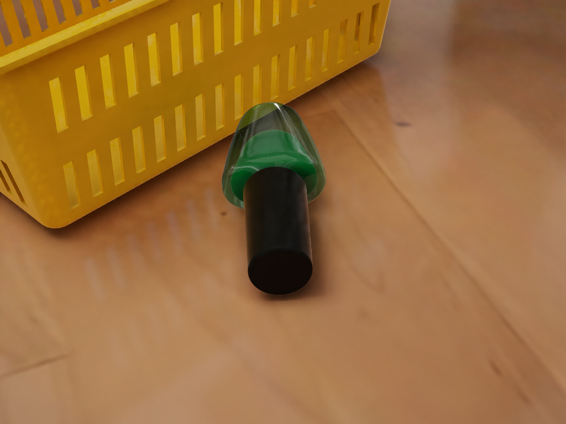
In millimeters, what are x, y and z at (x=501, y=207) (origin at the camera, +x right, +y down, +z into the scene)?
(57, -1, 251)

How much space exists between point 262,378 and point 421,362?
1.37 inches

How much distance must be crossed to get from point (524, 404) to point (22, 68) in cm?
12.9

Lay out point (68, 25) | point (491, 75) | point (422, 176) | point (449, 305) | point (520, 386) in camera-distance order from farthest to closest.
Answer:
point (68, 25) > point (491, 75) > point (422, 176) > point (449, 305) > point (520, 386)

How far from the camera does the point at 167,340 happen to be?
220 mm

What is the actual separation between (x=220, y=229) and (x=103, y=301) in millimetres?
37

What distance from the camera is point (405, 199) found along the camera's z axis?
25.6 centimetres

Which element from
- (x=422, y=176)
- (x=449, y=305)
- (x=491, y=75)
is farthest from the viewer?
(x=491, y=75)

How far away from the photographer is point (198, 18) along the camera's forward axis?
0.337 metres

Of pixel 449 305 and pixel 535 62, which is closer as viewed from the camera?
pixel 449 305

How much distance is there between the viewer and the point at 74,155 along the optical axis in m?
0.237

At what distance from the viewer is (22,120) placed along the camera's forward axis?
21.9 cm

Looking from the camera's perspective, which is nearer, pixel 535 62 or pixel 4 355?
pixel 4 355

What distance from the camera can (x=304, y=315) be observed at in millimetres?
224

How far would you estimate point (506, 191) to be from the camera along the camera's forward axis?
256mm

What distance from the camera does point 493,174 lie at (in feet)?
0.861

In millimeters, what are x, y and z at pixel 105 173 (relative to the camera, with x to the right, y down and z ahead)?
(-46, -10, 248)

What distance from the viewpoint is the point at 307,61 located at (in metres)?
0.309

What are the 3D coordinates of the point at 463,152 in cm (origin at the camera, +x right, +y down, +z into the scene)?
(5.1, -1.7, 27.1)

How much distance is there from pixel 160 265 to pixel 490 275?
0.081 m

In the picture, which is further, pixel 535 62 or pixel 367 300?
pixel 535 62

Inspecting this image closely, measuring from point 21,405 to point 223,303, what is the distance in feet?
0.168

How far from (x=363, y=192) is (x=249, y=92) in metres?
0.045
